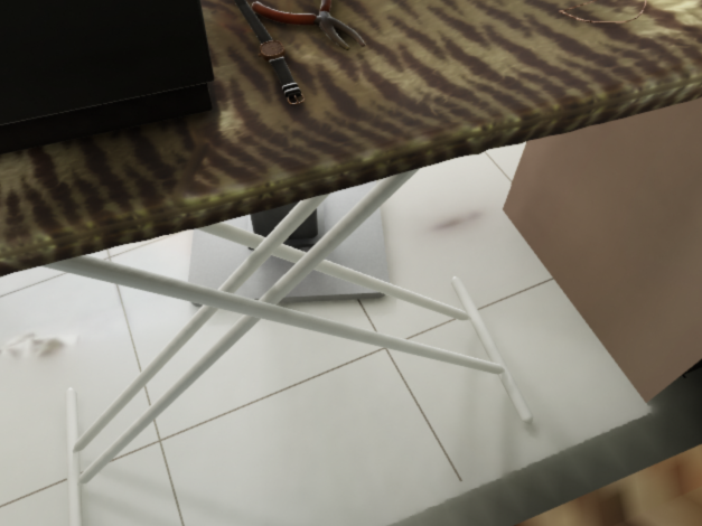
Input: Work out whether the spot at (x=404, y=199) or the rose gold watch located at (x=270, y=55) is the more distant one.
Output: the spot at (x=404, y=199)
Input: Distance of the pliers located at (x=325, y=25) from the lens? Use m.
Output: roughly 0.491m
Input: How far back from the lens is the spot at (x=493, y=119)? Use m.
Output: roughly 0.417m
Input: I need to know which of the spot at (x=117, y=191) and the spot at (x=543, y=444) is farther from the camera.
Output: the spot at (x=543, y=444)
